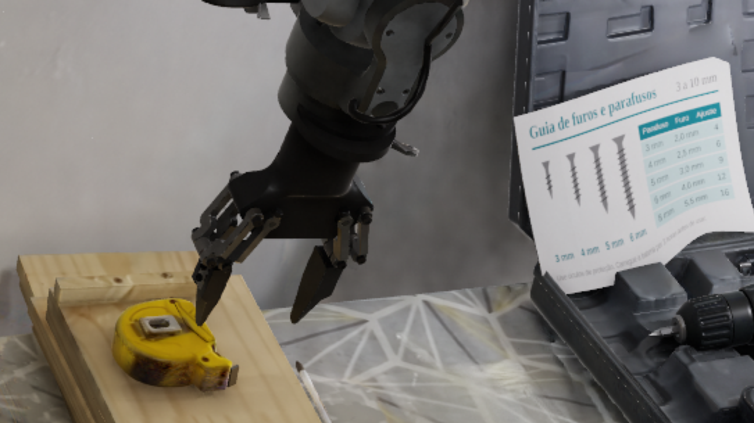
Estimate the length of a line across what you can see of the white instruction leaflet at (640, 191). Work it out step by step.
Real size ≈ 13.5 cm
Opposite edges: (614, 86), (658, 262)
Size in pixels = sqrt((658 - 614)^2 + (262 - 86)^2) = 181 px
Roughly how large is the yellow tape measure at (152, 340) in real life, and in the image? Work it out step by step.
Real size ≈ 6.8 cm
Opposite edges: (112, 336), (216, 348)
Size in pixels = sqrt((216 - 112)^2 + (348 - 336)^2) = 105 px
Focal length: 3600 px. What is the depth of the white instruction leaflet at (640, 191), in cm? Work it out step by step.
Distance = focal length * real size / size in pixels = 3600 * 13.5 / 181 = 268.5 cm
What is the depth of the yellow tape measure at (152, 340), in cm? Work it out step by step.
Distance = focal length * real size / size in pixels = 3600 * 6.8 / 105 = 233.1 cm
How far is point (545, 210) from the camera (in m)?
2.60
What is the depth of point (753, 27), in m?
2.69
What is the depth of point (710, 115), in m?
2.68
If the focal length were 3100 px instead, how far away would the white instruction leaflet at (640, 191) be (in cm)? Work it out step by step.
Distance = focal length * real size / size in pixels = 3100 * 13.5 / 181 = 231.2 cm
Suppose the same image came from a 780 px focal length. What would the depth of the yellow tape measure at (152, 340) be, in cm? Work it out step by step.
Distance = focal length * real size / size in pixels = 780 * 6.8 / 105 = 50.5 cm
